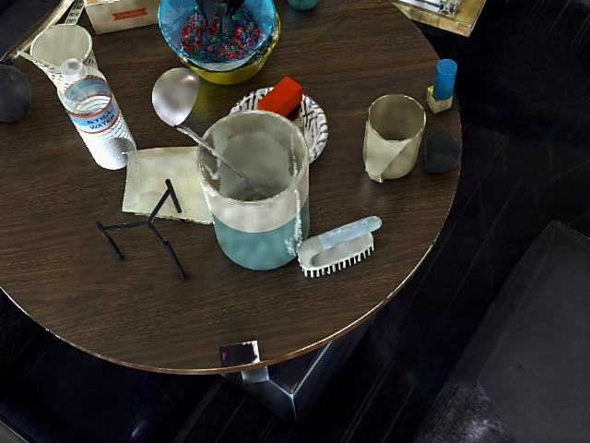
| camera-to-yellow green bowl @ (247, 71) distance | 37.3in |
| more distant of the surface at (435, 285) / the beige mug @ (386, 124) | the surface at (435, 285) |
| which nearer the ladle @ (182, 88) or the blue bowl @ (174, 19) | the ladle |
| shallower of the water bottle @ (98, 119) and the surface at (38, 77) | the water bottle @ (98, 119) |
| the surface at (169, 138)/the surface at (587, 289) farther from lens | the surface at (587, 289) |
| the blue cylinder block @ (442, 89) range from camera | 35.8in |
| the surface at (525, 217) z-depth | 79.6in |
